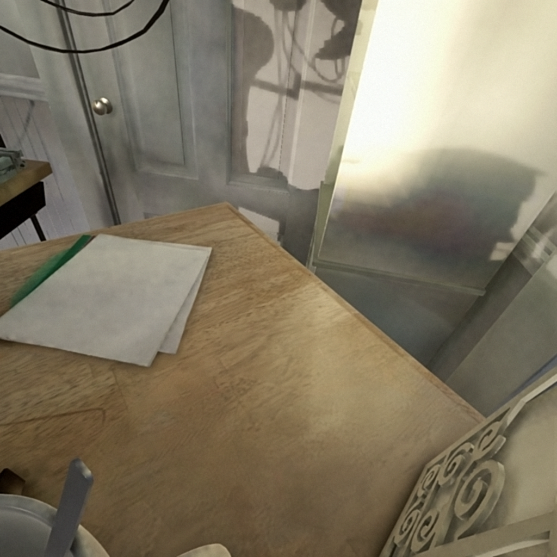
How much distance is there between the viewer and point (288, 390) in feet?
0.826

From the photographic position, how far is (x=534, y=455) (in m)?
0.116

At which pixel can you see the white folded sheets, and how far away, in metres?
(106,292), 0.308 metres

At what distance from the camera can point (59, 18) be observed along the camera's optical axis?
2.586 ft

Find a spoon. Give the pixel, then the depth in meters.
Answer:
(75, 501), 0.077 meters

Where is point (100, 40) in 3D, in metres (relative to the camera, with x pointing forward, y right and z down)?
(0.824, -0.489, -0.656)

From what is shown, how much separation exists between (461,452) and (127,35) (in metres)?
1.119

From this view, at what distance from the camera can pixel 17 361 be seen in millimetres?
244

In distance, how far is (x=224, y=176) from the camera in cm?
101.7

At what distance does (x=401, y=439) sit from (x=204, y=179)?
3.252ft

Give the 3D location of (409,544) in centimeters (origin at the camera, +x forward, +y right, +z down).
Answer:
(14.9, 6.5, 13.3)

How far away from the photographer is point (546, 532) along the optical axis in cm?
7.4

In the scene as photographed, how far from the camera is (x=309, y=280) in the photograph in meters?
0.365

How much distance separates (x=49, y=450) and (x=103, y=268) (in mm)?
189

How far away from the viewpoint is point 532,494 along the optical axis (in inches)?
4.06

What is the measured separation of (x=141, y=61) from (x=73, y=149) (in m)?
0.386

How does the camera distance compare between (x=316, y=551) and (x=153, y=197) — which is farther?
(x=153, y=197)

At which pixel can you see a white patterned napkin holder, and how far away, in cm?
(539, 530), 7.6 cm

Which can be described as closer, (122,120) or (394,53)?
(394,53)

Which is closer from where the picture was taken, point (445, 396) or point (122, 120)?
point (445, 396)
